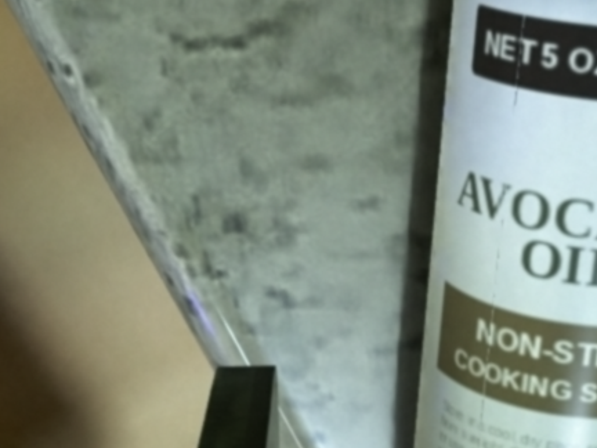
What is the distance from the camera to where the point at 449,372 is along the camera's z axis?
0.226 m

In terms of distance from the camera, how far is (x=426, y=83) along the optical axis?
247 mm

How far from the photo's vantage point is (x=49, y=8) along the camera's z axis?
241mm

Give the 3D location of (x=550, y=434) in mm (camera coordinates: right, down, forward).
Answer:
(42, 35, 216)

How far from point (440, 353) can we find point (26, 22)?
97 millimetres

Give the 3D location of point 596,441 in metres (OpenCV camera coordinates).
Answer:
(0.049, 0.036, 0.216)

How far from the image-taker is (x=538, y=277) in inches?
8.23

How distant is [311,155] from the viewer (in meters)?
0.251

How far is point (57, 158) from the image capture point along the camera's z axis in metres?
1.138

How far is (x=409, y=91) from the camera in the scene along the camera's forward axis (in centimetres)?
24.8

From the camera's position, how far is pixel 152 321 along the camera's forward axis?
119.2cm

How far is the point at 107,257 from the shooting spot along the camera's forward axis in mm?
1170

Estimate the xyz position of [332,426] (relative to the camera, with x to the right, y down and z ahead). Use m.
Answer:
(0.007, 0.042, 0.270)
